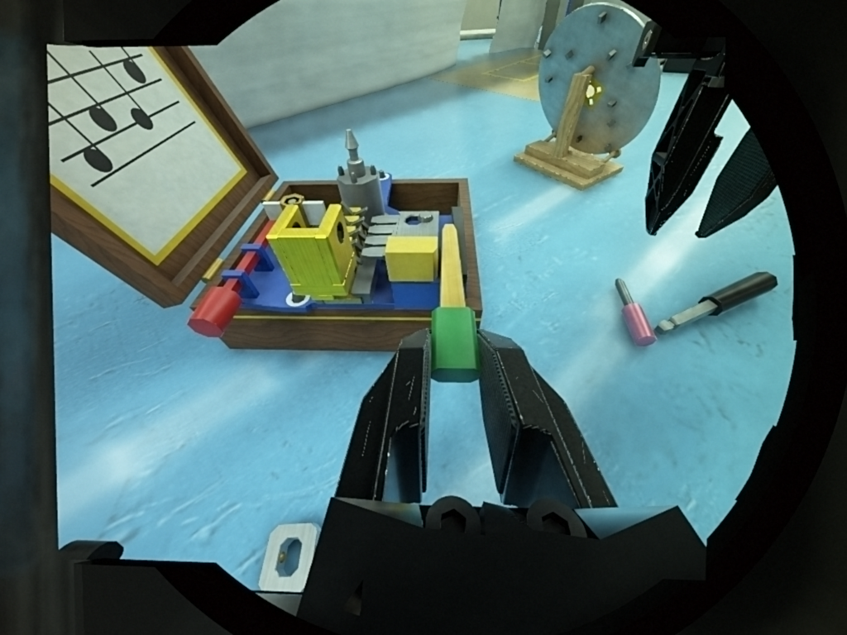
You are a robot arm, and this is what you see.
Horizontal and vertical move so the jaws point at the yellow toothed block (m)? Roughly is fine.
0.05 m to the left; 0.02 m up

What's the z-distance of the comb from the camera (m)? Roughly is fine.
0.13 m

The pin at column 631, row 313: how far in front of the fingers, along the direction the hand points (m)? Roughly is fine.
0.08 m

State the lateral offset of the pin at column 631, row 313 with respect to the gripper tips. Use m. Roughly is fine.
0.12 m to the right

